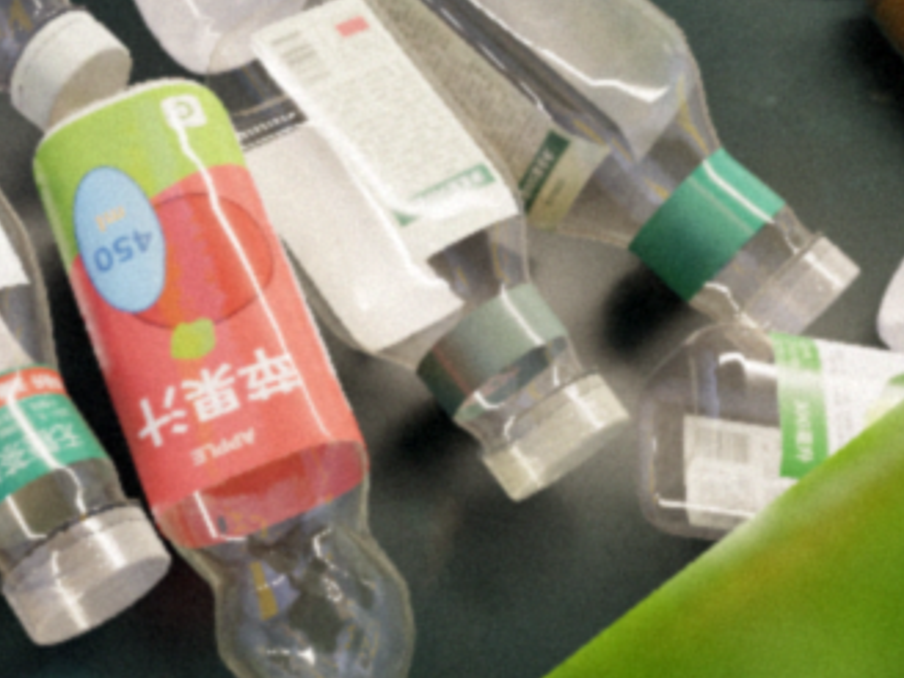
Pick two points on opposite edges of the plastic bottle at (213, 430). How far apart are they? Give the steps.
Actual size ≈ 5.6 cm
Edge pixels: (135, 461), (338, 382)
Size in pixels = sqrt((338 - 135)^2 + (461 - 382)^2) = 218 px
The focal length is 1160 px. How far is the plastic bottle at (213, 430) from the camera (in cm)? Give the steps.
Distance from the camera = focal length * actual size / size in pixels = 1160 * 5.6 / 218 = 29.8 cm
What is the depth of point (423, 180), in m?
0.323
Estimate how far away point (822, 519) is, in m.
0.135
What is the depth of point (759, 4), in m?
0.452
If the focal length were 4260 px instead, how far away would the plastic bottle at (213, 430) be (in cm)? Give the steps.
Distance from the camera = focal length * actual size / size in pixels = 4260 * 5.6 / 218 = 109.4 cm
